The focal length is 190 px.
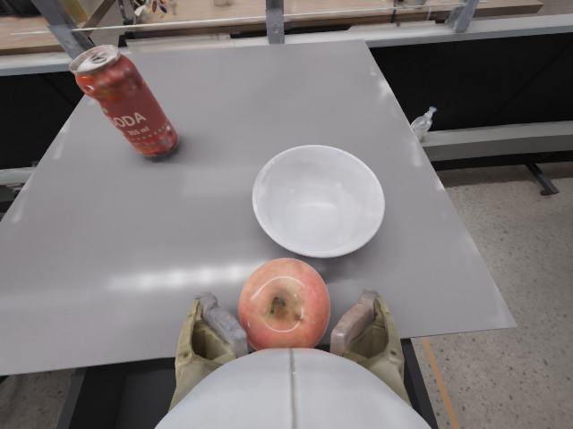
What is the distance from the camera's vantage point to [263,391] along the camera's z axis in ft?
0.176

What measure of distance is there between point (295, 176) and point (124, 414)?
51.6 centimetres

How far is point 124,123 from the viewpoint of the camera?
0.239 meters

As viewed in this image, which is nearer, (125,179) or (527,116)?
(125,179)

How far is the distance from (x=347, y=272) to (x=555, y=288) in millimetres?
1645

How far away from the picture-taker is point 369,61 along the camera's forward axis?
16.83 inches

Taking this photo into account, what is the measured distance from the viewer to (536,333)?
0.944 metres

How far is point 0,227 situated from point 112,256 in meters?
0.166

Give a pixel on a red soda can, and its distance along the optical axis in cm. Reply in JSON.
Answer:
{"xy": [108, 68], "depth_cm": 20.0}

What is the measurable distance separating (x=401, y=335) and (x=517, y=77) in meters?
1.232

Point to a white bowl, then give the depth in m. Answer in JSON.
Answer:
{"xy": [303, 197], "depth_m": 0.252}

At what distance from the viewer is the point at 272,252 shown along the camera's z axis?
9.15 inches

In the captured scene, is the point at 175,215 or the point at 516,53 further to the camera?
the point at 516,53

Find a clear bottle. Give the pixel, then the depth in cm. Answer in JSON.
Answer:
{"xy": [423, 121], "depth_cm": 86.0}

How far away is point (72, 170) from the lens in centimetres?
29.1

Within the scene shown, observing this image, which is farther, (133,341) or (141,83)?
(141,83)

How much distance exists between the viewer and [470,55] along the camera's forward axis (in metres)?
0.692

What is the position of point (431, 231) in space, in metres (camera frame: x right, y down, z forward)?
(0.185, 0.022, 0.244)

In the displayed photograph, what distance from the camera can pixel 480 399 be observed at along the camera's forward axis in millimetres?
834

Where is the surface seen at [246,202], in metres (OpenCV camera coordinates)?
(-0.055, -0.017, 0.264)
